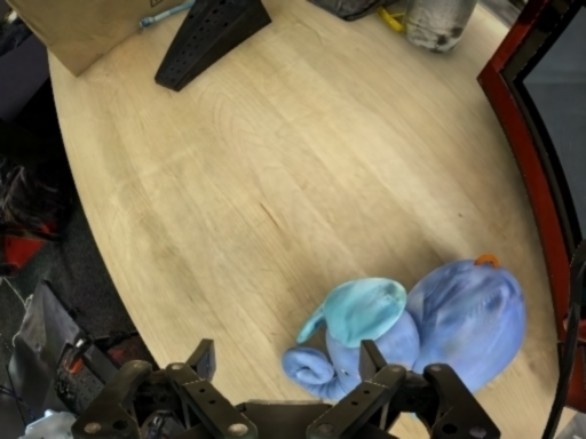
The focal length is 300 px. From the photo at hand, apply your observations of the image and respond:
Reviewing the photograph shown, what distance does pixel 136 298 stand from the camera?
348 mm

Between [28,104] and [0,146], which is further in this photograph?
[0,146]

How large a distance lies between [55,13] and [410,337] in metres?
0.675

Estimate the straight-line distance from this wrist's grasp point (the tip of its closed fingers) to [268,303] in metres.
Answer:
0.161

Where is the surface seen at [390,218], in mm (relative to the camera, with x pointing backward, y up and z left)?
(-347, 1, -116)

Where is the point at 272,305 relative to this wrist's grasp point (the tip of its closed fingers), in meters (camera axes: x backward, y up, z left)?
(-0.157, -0.017, 0.019)

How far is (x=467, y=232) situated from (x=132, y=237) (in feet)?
1.425

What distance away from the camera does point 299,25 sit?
431 millimetres

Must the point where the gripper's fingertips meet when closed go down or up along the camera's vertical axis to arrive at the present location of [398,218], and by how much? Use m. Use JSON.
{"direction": "up", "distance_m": 0.081}

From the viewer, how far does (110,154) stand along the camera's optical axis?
1.319 feet

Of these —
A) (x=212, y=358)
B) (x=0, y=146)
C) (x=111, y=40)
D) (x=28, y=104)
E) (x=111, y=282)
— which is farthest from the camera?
(x=111, y=282)

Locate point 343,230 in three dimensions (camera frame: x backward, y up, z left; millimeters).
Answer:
(-348, -13, -59)

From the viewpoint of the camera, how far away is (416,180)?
1.165ft

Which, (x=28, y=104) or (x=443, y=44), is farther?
(x=28, y=104)

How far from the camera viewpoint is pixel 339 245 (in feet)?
1.130

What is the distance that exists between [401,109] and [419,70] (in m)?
0.087

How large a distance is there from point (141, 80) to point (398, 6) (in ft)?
1.555

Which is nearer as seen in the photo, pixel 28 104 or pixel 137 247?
pixel 137 247

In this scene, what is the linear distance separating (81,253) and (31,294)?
49.8 centimetres

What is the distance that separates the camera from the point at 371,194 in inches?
13.98

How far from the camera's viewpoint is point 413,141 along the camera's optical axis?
1.205 feet

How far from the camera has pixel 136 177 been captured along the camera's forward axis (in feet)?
1.272

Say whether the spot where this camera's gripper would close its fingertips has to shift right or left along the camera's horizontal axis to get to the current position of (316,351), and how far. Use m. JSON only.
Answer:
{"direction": "right", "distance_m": 0.026}

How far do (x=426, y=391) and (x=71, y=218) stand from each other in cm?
178.5

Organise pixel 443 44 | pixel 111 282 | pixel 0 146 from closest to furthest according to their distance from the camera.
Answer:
pixel 443 44 → pixel 0 146 → pixel 111 282

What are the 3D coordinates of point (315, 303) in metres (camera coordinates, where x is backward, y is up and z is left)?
(-0.331, -0.095, -0.025)

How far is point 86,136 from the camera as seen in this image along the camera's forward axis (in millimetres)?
417
